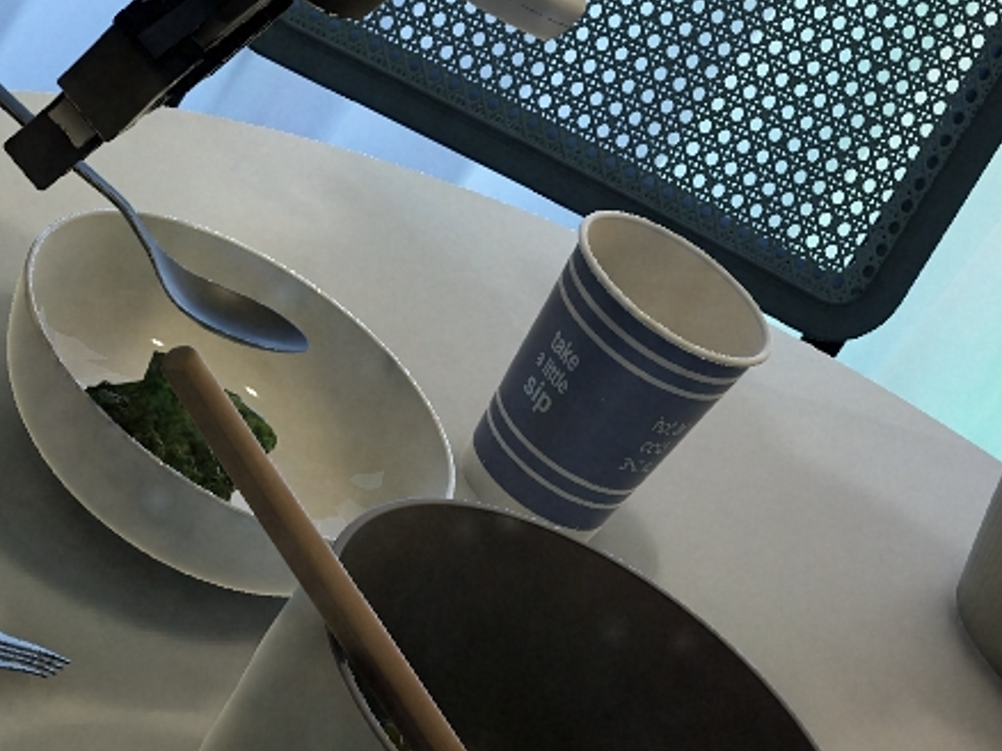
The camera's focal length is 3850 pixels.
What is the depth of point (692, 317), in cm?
153.8
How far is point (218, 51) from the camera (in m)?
1.27
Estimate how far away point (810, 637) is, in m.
1.58
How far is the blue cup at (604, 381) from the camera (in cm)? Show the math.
Real size ≈ 7.4 cm
Opposite edges: (524, 339), (692, 427)
Size in pixels = √((692 − 524)² + (427 − 339)²) = 190 px
Distance = focal length × real size ÷ size in pixels = 3850 × 7.4 ÷ 190 = 149.9 cm
